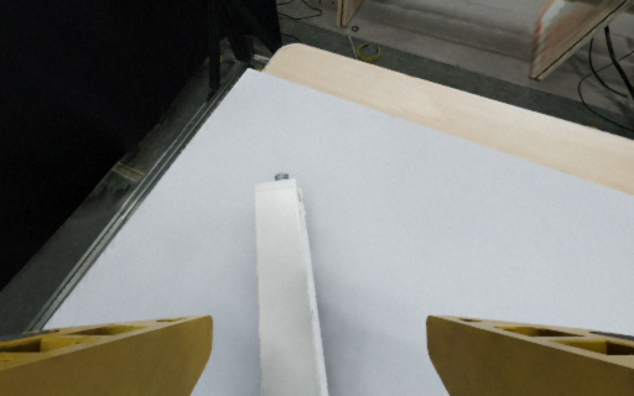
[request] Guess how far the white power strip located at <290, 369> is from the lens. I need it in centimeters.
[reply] The white power strip located at <290, 369> sits 8.8 cm from the camera.
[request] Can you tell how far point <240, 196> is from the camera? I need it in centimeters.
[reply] Looking through the camera, point <240, 196> is about 19.3 cm away.
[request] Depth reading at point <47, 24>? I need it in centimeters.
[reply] The distance from the camera to point <47, 24> is 61.2 cm.
